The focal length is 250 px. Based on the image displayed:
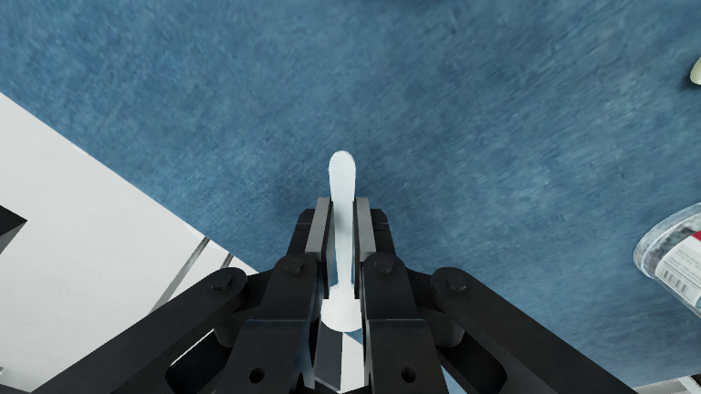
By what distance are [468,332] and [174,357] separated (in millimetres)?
65

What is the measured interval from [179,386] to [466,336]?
0.077 meters

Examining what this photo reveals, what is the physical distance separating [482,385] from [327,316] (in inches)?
4.62

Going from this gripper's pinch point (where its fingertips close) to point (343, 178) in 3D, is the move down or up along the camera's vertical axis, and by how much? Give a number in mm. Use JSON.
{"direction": "up", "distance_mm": 19}

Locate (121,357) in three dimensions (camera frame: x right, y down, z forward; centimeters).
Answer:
(-4.6, 3.2, 5.1)

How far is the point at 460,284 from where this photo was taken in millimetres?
65

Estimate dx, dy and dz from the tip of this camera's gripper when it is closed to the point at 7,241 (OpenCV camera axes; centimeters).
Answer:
(-34.2, 3.3, 14.7)

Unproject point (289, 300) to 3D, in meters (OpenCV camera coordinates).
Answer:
(-0.015, 0.025, 0.062)

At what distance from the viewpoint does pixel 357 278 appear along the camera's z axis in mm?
84

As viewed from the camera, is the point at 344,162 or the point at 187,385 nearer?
the point at 187,385

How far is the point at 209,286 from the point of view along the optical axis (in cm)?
6.6

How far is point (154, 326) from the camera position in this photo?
0.184 ft

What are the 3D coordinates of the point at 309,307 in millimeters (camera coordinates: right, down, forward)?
(-10, 27, 61)

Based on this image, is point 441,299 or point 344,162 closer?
point 441,299

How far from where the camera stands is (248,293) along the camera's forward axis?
6.9 centimetres

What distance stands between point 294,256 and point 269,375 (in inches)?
1.36

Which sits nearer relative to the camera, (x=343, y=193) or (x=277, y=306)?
(x=277, y=306)

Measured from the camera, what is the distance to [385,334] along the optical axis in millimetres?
50

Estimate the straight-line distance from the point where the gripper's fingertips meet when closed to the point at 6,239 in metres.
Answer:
0.364

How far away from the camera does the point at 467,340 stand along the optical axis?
7.3 cm

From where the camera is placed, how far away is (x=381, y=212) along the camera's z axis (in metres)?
0.105

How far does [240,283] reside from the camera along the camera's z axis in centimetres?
6.7

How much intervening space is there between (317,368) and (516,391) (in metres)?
0.469

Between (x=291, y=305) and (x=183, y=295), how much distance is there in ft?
0.091

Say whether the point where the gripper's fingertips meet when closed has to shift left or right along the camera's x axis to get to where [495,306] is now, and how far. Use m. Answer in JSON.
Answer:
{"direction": "right", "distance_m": 0.037}
